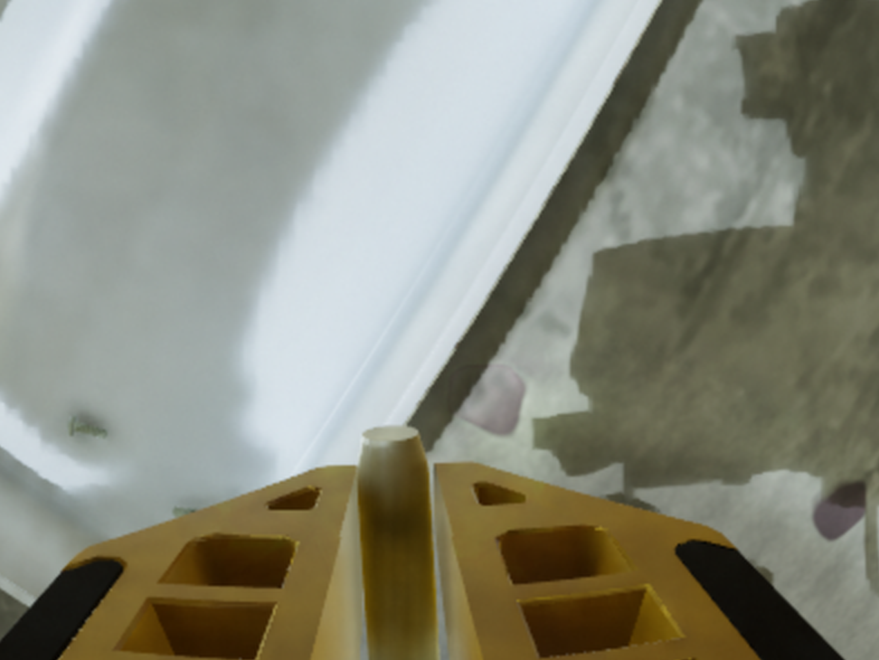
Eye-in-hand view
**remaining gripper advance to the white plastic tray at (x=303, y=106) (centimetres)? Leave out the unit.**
12

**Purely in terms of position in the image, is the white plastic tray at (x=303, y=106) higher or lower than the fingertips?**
higher

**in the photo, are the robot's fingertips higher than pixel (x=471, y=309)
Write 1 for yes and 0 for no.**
0

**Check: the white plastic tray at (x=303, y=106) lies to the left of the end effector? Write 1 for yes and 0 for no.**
1

